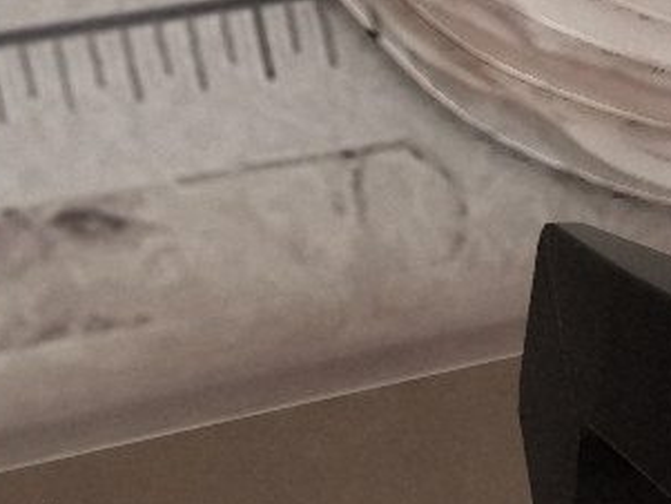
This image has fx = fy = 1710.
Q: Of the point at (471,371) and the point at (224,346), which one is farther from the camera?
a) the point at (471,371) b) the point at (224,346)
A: a
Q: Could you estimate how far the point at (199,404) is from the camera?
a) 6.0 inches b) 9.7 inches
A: b
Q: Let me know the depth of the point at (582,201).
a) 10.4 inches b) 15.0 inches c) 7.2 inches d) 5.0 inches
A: a
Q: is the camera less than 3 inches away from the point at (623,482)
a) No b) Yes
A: a
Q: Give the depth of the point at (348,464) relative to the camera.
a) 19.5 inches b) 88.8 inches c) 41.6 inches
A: c
